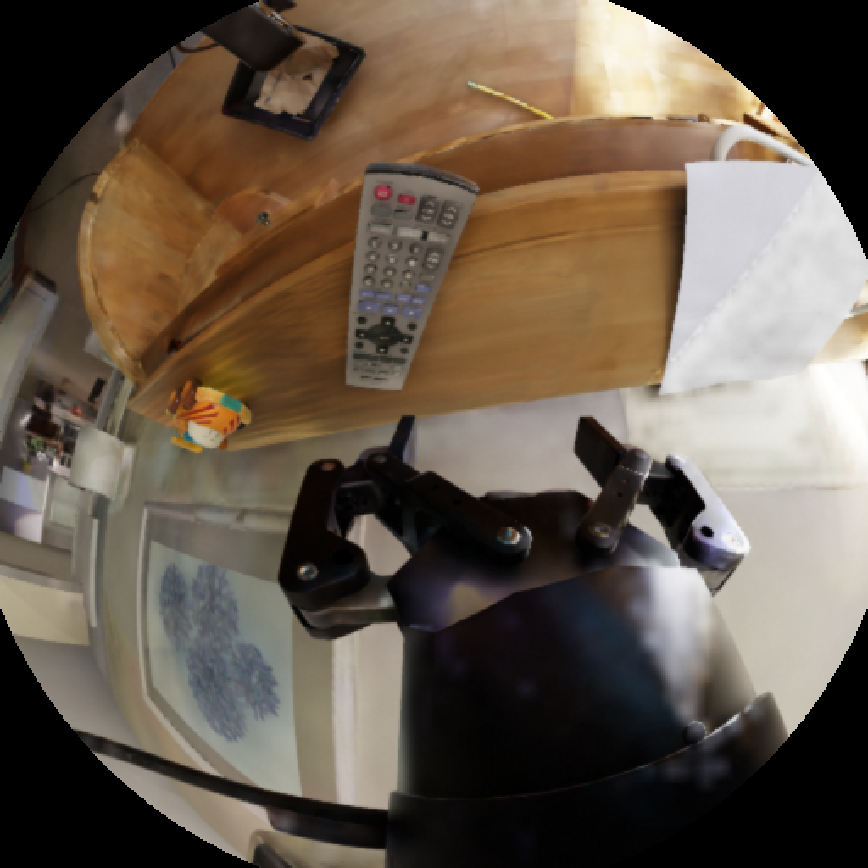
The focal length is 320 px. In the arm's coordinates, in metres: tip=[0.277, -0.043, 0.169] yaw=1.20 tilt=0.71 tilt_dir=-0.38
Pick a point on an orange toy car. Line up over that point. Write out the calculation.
Orange toy car: at (219, 411)
Going straight down, the gripper lands at: (485, 304)
Offset right in the picture ≈ -0.254 m
Offset up in the picture ≈ -0.085 m
Picture right, in the arm's axes = (cos(yaw), sin(yaw)) = (cos(1.20), sin(1.20)) = (0.362, 0.932)
Picture up, in the arm's axes = (-sin(yaw), cos(yaw)) = (-0.932, 0.362)
Move = offset right × picture right + offset up × picture up = -0.254 × (0.362, 0.932) + (-0.085) × (-0.932, 0.362) = (-0.013, -0.267) m
Goal = tip + move = (0.277, -0.043) + (-0.013, -0.267) = (0.264, -0.310) m
Length of the move = √((-0.013)² + (-0.267)²) = 0.267 m
Lined up to begin with (within 0.02 m)? 0.267 ≥ 0.02, so no
